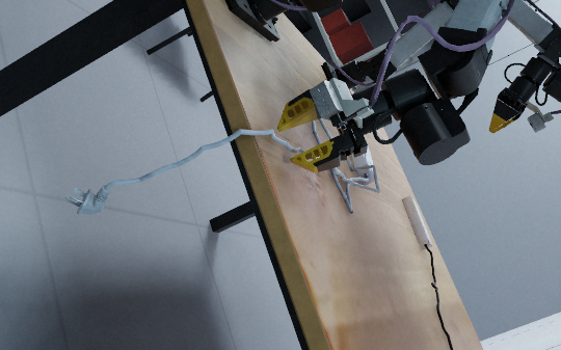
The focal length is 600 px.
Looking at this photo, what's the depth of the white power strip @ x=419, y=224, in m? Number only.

1.69

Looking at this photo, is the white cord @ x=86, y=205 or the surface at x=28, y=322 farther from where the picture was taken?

surface at x=28, y=322

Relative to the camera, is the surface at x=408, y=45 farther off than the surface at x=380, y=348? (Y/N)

Y

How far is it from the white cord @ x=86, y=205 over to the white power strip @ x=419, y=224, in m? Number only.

1.12

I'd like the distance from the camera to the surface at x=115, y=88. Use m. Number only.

2.09

